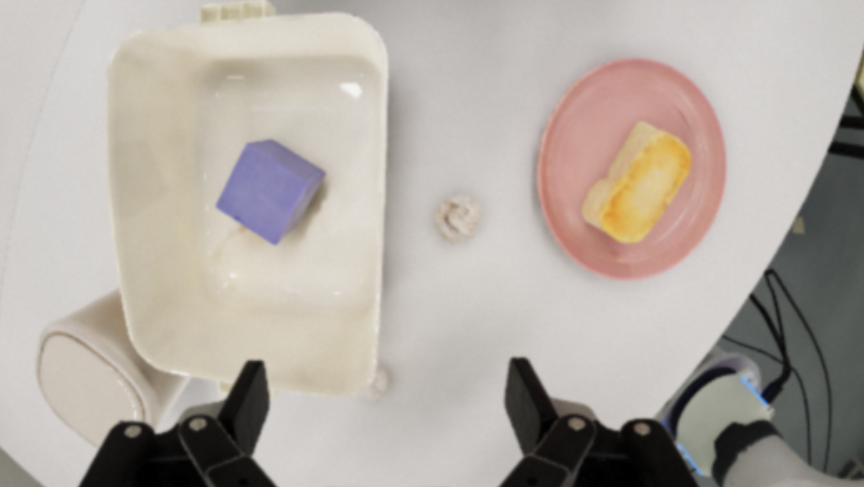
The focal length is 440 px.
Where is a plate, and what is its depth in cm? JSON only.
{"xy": [660, 97], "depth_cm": 33.6}
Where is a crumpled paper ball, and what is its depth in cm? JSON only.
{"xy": [461, 218], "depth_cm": 35.4}
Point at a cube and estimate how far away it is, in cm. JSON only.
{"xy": [281, 175], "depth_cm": 32.0}
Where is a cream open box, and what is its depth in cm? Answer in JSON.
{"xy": [171, 167], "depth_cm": 33.4}
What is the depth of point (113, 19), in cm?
36.0
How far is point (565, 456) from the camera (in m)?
0.09
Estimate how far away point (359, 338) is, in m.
0.35
